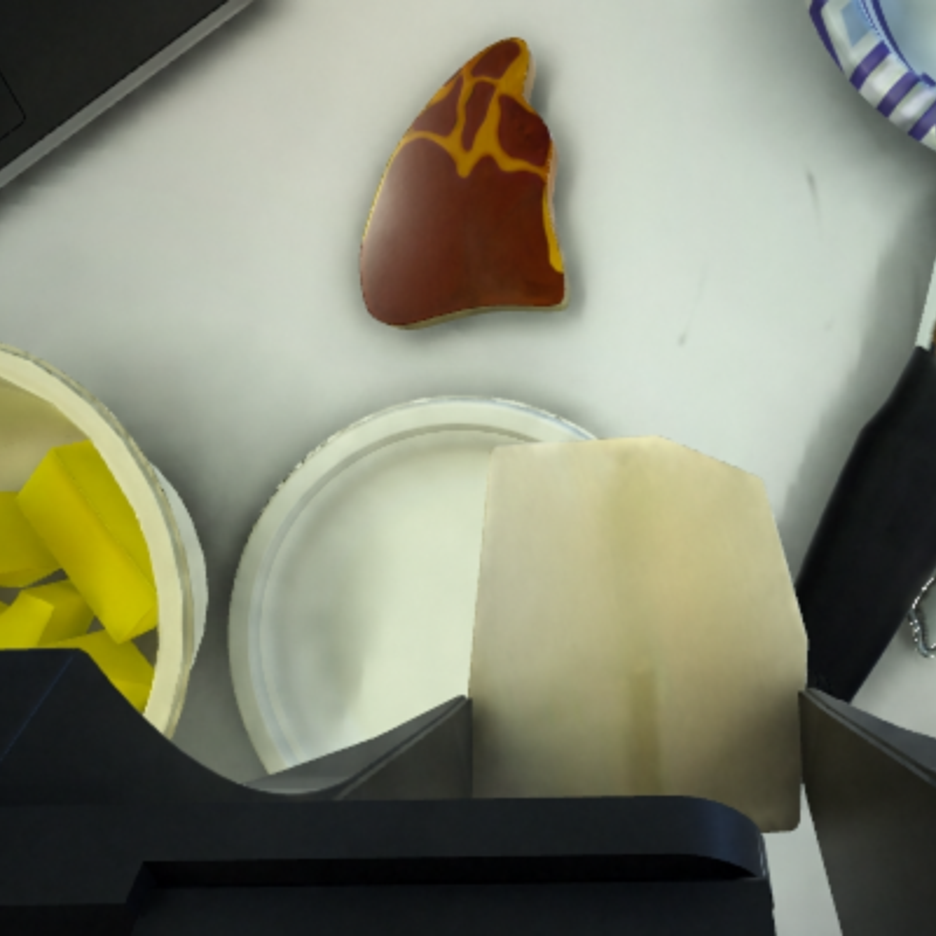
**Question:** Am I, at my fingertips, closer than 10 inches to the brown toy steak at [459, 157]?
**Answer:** Yes.

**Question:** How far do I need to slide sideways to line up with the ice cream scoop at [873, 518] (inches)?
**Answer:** The horizontal offset in the image from the tool tip to the ice cream scoop at [873, 518] is 2.7 inches to the right.

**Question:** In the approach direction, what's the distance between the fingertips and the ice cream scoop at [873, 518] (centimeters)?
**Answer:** The approach-axis offset between the TCP and the ice cream scoop at [873, 518] is 8.7 centimeters.

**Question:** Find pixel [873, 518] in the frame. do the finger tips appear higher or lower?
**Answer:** The finger tips are lower in the frame.

